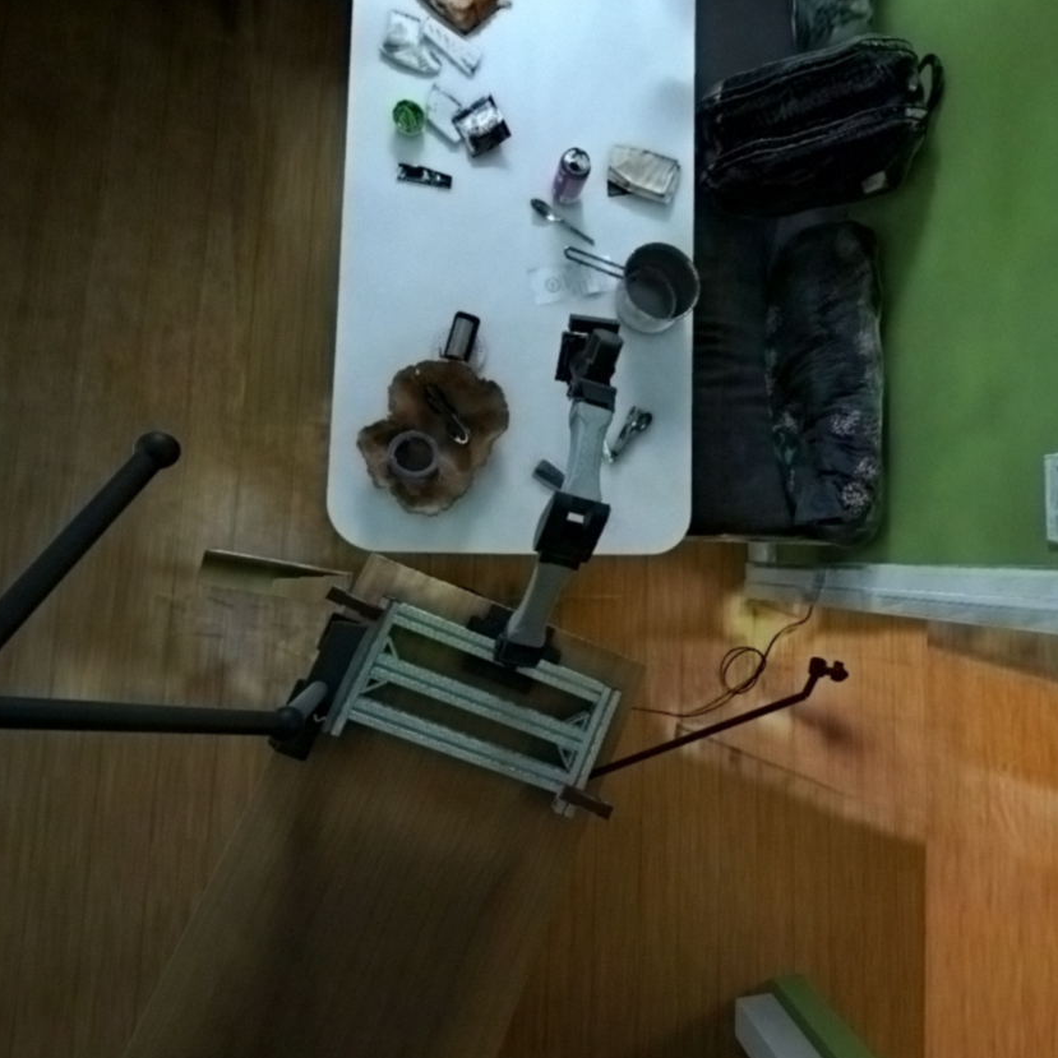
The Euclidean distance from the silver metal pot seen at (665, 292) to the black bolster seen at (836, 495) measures 0.63 meters.
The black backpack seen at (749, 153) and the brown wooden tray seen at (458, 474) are 1.05 meters apart.
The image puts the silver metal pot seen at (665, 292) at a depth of 1.49 meters.
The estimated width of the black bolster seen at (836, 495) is 0.29 meters.
